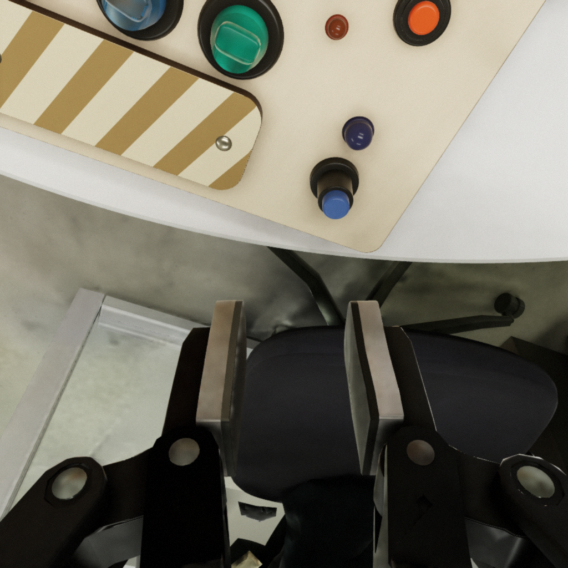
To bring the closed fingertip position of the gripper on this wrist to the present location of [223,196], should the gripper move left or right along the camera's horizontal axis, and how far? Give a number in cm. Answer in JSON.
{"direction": "left", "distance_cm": 2.4}

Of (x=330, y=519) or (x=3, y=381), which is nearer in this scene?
(x=330, y=519)

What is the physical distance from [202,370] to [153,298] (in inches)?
47.47

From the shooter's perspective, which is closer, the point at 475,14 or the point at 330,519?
the point at 475,14

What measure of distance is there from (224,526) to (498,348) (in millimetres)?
749

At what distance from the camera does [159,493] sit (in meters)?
0.080

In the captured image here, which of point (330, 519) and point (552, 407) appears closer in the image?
point (552, 407)

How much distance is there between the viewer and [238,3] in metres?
0.124

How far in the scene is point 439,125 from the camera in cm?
14.5

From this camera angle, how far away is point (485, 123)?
0.173 meters

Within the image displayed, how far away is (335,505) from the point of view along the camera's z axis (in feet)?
2.730

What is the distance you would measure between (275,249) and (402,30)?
873 millimetres

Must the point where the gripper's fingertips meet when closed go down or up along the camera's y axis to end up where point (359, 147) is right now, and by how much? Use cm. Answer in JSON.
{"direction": "up", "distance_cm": 5.1}

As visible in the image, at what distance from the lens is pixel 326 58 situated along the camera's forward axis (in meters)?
0.134

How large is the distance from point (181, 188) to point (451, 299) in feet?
3.792

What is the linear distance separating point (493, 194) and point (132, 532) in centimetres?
17.3

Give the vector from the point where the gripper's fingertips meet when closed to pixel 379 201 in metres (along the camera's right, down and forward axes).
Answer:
(0.029, -0.038, 0.037)

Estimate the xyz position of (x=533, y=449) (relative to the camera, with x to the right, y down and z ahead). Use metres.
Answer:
(0.572, 0.380, 1.108)

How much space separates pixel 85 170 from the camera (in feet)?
0.633

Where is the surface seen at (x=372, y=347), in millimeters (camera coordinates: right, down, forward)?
(19, 14, 106)

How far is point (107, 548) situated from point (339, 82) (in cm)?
12.6

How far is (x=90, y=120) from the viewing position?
144 mm

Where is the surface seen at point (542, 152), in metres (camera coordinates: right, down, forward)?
(0.096, -0.049, 0.179)

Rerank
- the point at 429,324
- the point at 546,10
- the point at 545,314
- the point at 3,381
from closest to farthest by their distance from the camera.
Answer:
1. the point at 546,10
2. the point at 429,324
3. the point at 545,314
4. the point at 3,381

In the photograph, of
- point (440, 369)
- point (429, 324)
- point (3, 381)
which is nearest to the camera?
point (440, 369)

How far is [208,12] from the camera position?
0.126 m

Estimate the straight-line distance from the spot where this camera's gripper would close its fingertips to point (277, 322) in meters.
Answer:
1.185
